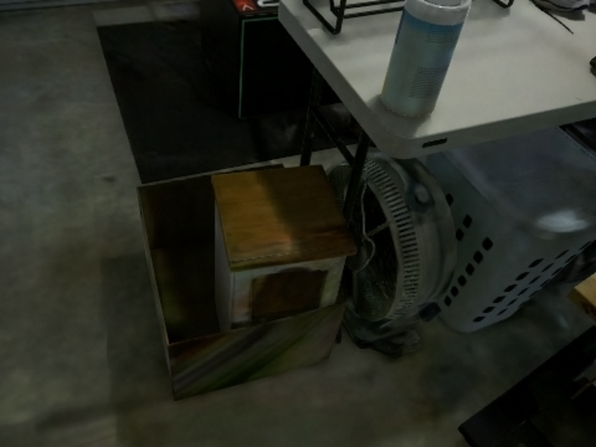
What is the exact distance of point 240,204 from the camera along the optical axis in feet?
4.095

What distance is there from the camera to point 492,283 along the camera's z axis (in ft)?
4.813

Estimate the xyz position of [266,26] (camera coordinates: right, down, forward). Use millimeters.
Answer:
(-125, -772, 2035)

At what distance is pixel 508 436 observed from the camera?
58.80 inches

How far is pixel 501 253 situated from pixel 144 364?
1.045m

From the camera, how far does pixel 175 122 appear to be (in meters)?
2.255

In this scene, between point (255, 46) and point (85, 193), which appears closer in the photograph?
point (85, 193)

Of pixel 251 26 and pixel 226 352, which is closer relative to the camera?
pixel 226 352

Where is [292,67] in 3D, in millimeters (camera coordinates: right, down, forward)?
(-25, -669, 2228)

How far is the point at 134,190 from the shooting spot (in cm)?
197.3

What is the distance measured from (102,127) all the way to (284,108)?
80.7 centimetres

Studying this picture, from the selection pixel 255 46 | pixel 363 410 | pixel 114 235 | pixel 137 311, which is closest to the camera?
pixel 363 410

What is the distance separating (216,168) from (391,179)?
0.940 m

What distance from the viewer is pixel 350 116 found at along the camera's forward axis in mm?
2255

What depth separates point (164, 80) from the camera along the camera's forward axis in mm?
2457

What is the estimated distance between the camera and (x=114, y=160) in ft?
6.792

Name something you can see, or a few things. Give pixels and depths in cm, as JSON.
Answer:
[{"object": "black rack", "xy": [333, 30], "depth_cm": 119.4}, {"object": "cardboard box", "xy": [168, 256], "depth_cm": 178.0}, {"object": "wooden-topped furniture", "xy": [265, 273], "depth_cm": 119.1}]

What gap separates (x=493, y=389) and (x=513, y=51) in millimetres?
979
